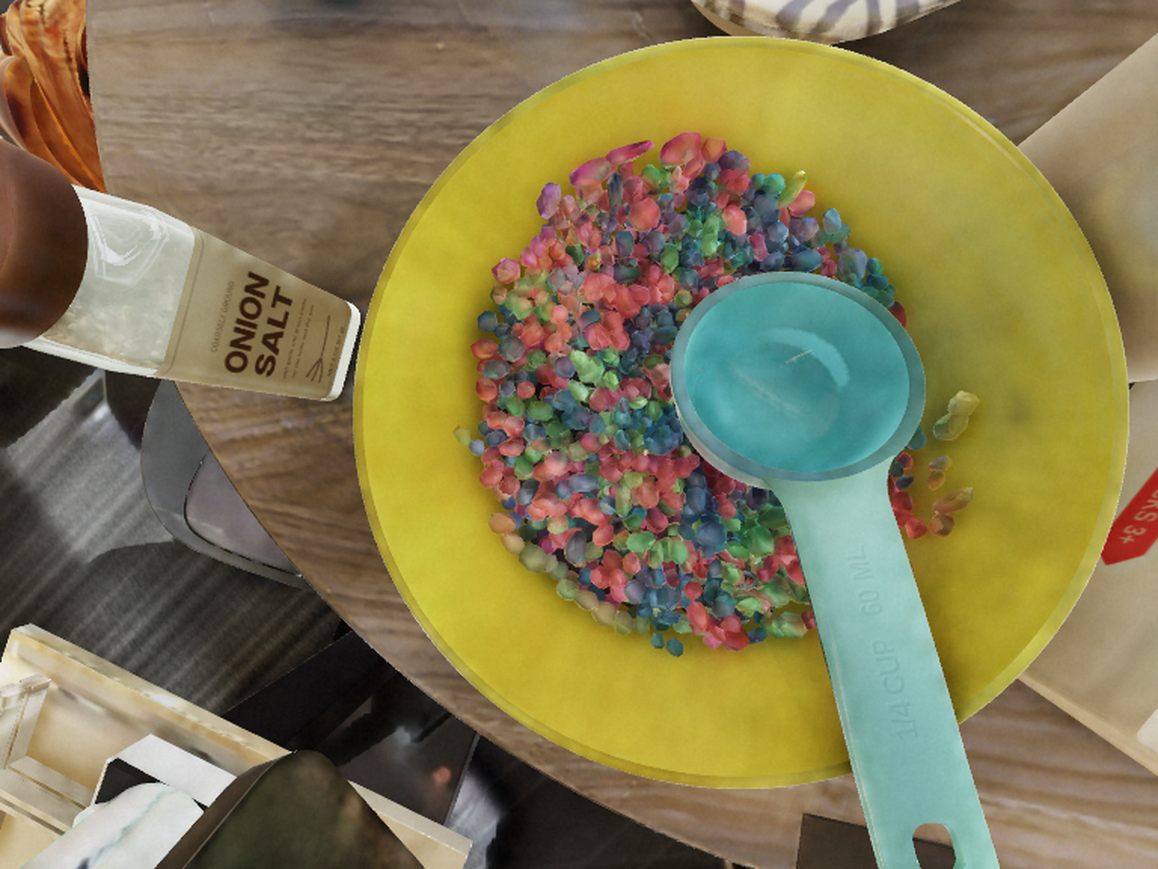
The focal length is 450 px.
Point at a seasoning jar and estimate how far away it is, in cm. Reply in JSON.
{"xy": [151, 293], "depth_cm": 11.2}
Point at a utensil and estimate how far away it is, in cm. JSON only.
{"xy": [771, 420], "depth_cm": 14.5}
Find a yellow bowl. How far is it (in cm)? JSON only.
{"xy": [566, 679], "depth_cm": 12.1}
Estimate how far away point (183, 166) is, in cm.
20.5
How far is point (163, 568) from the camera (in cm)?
137.4
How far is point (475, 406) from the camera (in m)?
0.151
